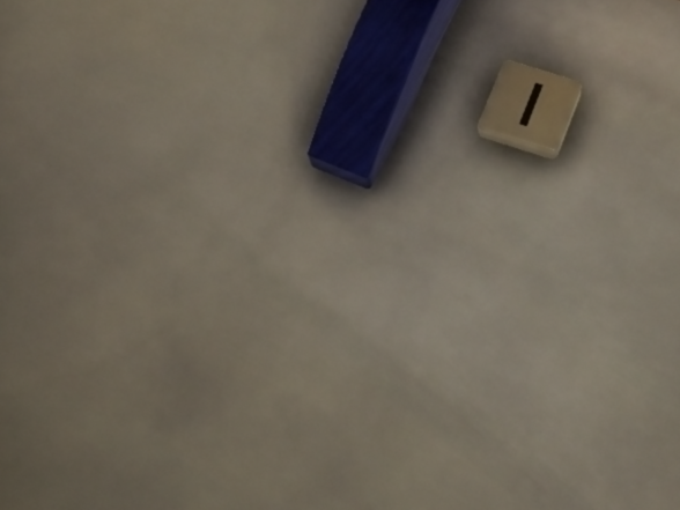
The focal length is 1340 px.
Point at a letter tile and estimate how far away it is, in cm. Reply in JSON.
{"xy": [538, 117], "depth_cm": 29.8}
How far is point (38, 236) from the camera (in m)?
0.292
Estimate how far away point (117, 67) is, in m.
0.309
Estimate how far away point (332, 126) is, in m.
0.291
